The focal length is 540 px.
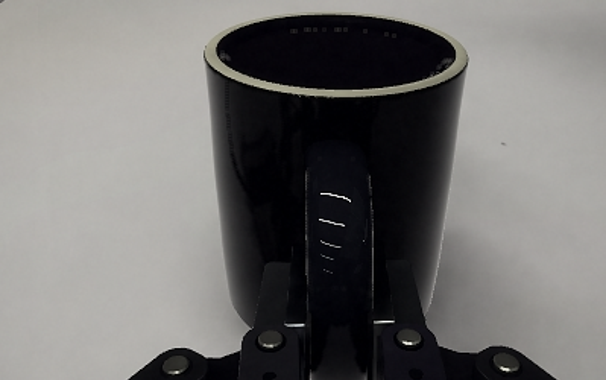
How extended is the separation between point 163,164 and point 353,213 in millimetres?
190

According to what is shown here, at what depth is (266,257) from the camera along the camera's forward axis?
170mm

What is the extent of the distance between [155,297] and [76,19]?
0.266m

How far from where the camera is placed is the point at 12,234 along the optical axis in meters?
0.257

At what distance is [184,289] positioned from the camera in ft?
0.758

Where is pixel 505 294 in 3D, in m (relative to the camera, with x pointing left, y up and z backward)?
(-0.084, -0.043, -0.223)

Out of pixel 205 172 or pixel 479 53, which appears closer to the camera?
pixel 205 172

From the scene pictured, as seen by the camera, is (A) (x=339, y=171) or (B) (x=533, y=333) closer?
(A) (x=339, y=171)

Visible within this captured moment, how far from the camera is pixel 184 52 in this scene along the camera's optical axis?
0.367 meters

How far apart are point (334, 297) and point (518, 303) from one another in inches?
5.21

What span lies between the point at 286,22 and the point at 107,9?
271mm

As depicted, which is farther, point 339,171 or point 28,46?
point 28,46

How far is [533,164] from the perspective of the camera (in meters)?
0.278

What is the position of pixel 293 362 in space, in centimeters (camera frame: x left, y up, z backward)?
(0.2, -3.4, -10.6)

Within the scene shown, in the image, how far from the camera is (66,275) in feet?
0.783

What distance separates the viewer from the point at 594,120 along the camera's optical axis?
0.991 feet

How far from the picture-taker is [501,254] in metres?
0.237

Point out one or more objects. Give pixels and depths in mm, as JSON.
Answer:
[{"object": "black cup", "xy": [363, 95], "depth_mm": 136}]
